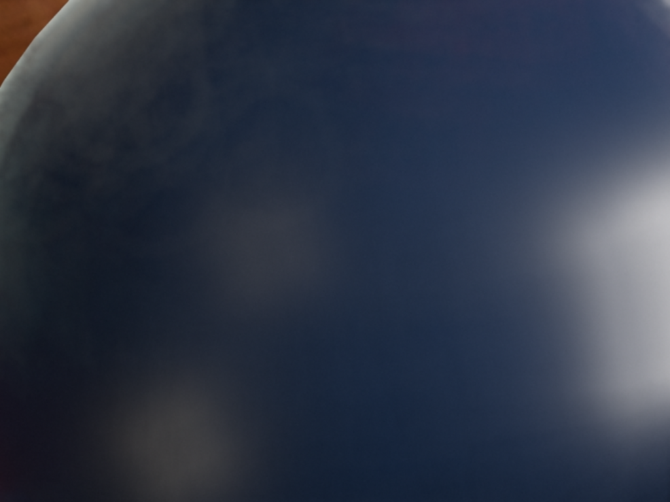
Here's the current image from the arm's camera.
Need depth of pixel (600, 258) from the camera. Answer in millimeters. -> 30 mm, roughly.
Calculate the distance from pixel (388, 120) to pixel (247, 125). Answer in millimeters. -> That's roughly 8 mm.
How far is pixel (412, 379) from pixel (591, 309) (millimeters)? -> 10 mm or so.
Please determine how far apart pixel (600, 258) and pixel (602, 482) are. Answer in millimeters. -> I get 12 mm.
